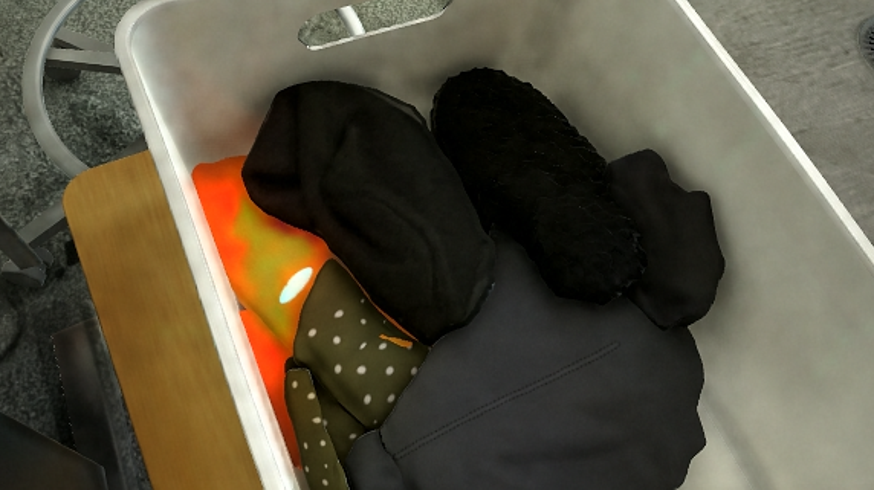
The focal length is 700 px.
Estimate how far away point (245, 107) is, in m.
0.43
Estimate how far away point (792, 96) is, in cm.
150.4
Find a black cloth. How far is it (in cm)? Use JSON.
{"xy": [417, 269], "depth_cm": 37.4}
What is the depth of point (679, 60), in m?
0.40
